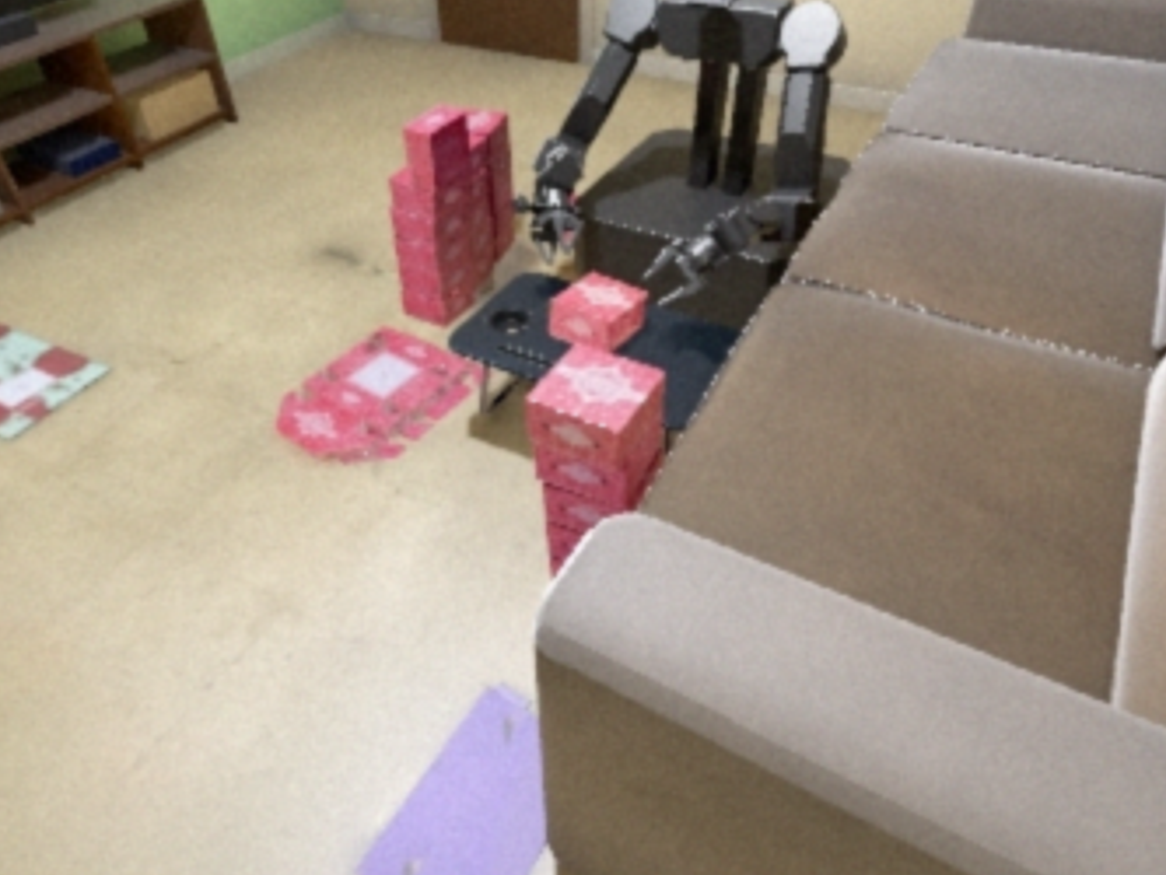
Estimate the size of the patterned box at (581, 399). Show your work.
Physical size ≈ 16.4 cm
Edge pixels: (539, 382), (650, 427)
Size in pixels = √((650 - 539)² + (427 - 382)²) = 120 px
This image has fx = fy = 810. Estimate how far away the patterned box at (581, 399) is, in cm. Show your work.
Distance = focal length · physical size / size in pixels = 810 · 16.4 / 120 = 110.7 cm
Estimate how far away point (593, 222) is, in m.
2.03
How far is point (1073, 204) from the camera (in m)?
1.48
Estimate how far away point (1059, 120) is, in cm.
176.2
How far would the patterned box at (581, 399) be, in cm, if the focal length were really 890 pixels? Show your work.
Distance = focal length · physical size / size in pixels = 890 · 16.4 / 120 = 121.6 cm
